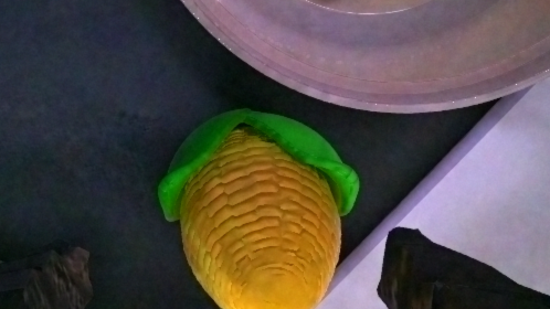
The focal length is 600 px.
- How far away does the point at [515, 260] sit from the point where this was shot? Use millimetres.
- 200 millimeters
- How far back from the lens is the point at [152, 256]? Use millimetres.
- 202 millimeters
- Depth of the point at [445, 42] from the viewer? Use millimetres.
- 159 millimeters
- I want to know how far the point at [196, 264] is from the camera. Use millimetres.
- 134 millimeters
